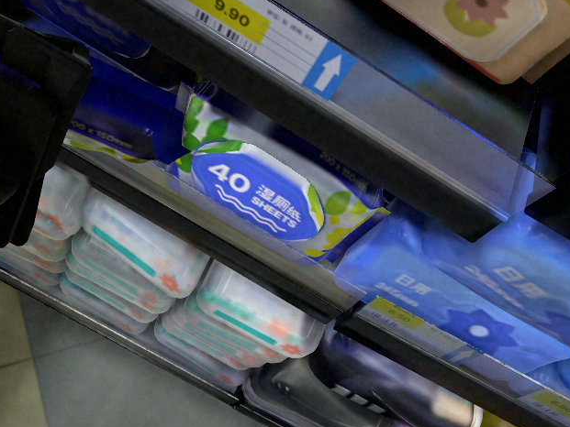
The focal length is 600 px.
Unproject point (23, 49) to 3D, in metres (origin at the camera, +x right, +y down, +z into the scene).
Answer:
(-0.141, -0.089, 0.321)

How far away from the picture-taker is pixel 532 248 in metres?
0.350

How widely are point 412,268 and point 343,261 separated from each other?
0.244 ft

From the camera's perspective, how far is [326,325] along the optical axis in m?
0.580

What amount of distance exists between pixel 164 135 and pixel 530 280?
10.18 inches

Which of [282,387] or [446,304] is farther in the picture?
[282,387]

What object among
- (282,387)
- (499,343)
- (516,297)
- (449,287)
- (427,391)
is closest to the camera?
(516,297)

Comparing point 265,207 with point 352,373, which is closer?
point 265,207

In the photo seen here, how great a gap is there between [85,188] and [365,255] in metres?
0.259

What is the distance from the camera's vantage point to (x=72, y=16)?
467mm

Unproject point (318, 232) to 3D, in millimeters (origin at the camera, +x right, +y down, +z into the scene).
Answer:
(26, 15, 465)

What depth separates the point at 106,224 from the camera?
1.747ft

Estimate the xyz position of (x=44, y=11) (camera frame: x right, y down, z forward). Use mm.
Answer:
(-195, -164, 483)

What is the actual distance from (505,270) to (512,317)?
2.79 inches

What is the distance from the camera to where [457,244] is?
392mm

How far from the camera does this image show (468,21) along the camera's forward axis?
0.333 meters

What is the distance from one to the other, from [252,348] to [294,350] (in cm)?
4.9

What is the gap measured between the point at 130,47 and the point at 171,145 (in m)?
0.101

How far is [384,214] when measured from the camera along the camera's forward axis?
1.472 ft

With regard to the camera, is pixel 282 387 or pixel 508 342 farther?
pixel 282 387

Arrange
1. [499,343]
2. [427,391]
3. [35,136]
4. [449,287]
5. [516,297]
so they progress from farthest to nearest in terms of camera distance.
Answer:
1. [427,391]
2. [499,343]
3. [449,287]
4. [516,297]
5. [35,136]

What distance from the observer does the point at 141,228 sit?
1.763 feet

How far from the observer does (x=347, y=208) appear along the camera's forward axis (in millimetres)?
437
